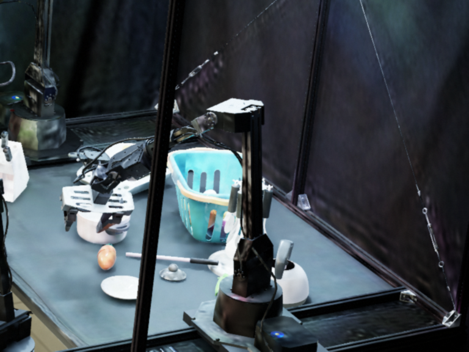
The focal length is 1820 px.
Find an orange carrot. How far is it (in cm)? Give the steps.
Pixel: (104, 258)
Endpoints: (97, 256), (115, 256)
Span in pixels = 115 − 97 = 18 px
Real span ≈ 3.8 cm
Distance = focal length × real span / span in pixels = 1820 × 3.8 / 18 = 384.2 cm
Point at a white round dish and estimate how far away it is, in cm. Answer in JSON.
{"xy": [116, 286], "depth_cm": 369.0}
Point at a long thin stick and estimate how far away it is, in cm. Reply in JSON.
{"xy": [206, 261], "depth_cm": 381.2}
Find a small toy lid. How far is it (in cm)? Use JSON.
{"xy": [172, 271], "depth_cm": 375.8}
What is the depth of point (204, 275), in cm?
379.1
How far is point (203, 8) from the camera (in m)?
4.409
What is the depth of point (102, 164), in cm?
366.0
